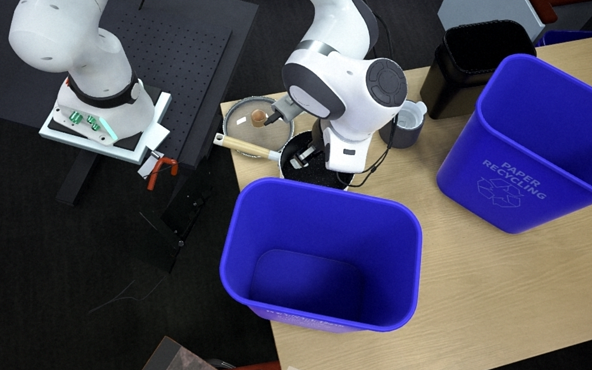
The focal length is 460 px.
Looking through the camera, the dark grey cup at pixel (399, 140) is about 1.069 metres away.
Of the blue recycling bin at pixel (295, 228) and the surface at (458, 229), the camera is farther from the surface at (458, 229).
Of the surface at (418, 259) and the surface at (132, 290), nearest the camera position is the surface at (418, 259).
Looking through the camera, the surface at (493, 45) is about 1.075 metres away.
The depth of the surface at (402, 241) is 0.750 metres.
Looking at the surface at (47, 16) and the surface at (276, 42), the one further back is the surface at (276, 42).
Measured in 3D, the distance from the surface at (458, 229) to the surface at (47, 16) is 0.886 metres.
